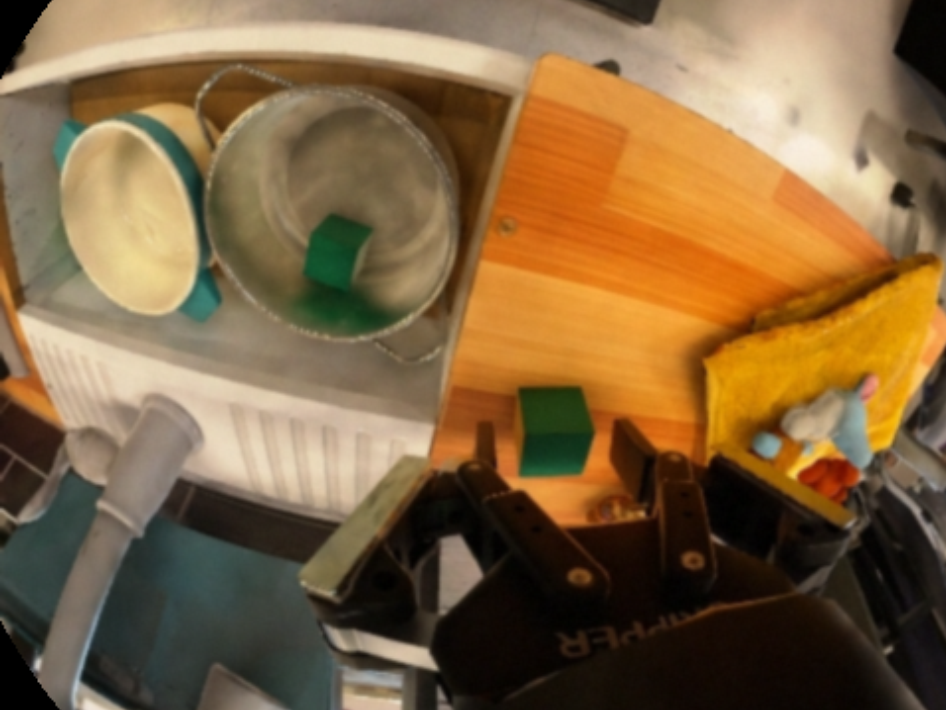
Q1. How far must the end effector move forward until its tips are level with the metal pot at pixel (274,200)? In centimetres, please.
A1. 6.6cm

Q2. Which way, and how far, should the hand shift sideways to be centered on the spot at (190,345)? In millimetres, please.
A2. left 205mm

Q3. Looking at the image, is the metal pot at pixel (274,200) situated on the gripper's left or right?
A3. left

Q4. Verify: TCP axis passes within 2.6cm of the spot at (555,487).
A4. no

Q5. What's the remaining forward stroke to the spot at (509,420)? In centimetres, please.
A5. 1.9cm

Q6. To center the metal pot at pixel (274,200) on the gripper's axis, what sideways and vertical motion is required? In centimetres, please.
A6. left 15.7cm, up 11.7cm

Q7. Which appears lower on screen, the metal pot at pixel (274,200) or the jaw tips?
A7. the jaw tips

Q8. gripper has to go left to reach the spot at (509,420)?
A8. yes

